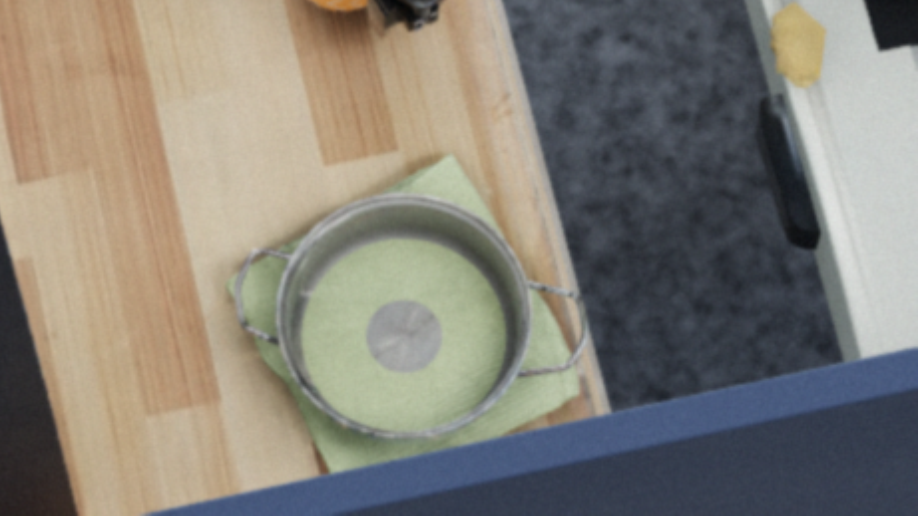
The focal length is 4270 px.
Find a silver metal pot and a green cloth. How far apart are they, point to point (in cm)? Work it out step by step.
Silver metal pot: at (423, 214), depth ≈ 164.6 cm
Green cloth: at (413, 399), depth ≈ 163.8 cm
Gap in the image plane ≈ 7.1 cm
Depth gap = 164.6 - 163.8 = 0.8 cm
Straight-line distance = √(gap in the image plane² + depth gap²) = √(7.1² + 0.8²) = 7.1 cm
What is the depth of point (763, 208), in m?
2.226
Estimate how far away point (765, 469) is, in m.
1.388
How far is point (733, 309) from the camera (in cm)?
220.7
